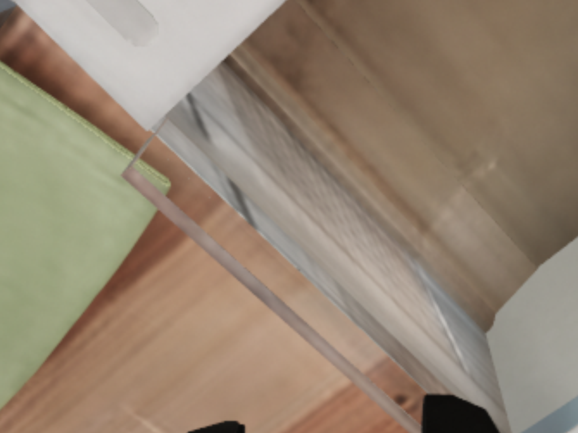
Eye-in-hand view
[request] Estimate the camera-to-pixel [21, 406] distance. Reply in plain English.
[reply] Its depth is about 229 millimeters.
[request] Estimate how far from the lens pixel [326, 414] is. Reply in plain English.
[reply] The camera is 222 millimeters from pixel [326, 414].
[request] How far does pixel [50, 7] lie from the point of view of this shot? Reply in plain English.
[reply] Pixel [50, 7] sits about 180 millimeters away.
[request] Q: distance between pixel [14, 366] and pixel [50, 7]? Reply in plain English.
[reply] Approximately 95 millimeters.
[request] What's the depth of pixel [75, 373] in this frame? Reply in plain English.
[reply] Maybe 223 millimeters.
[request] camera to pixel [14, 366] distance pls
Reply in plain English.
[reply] Close to 216 millimeters.
